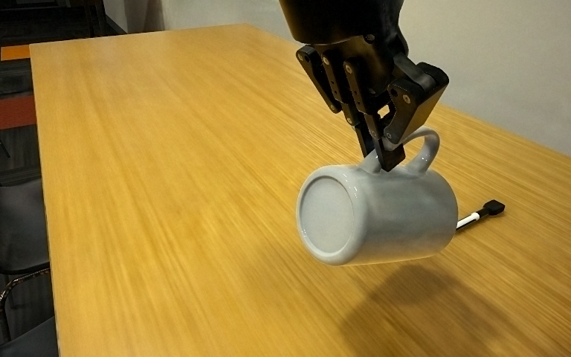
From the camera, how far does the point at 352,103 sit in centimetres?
31.0

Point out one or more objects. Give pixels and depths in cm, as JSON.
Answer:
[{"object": "white cup", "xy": [385, 213], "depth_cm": 31.5}]

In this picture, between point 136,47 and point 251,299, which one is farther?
point 136,47

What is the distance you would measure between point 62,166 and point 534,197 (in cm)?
69.4

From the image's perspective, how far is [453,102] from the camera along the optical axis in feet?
3.367

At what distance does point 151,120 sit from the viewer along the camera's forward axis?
797 millimetres

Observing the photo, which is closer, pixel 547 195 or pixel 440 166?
pixel 547 195

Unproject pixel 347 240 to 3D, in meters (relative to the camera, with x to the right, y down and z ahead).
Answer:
(0.047, 0.047, 0.316)

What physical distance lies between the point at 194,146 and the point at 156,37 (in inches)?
34.44

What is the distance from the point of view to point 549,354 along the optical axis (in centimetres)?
35.8

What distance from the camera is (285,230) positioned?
19.90 inches

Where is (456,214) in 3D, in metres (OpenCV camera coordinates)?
(0.151, 0.032, 0.368)

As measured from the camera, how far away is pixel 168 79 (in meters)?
1.012

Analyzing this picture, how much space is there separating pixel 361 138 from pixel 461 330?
0.668 ft

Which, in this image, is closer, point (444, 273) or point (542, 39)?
point (444, 273)

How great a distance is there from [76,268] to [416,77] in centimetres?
39.7

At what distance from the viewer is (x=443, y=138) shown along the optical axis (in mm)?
730

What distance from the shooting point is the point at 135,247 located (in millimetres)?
477
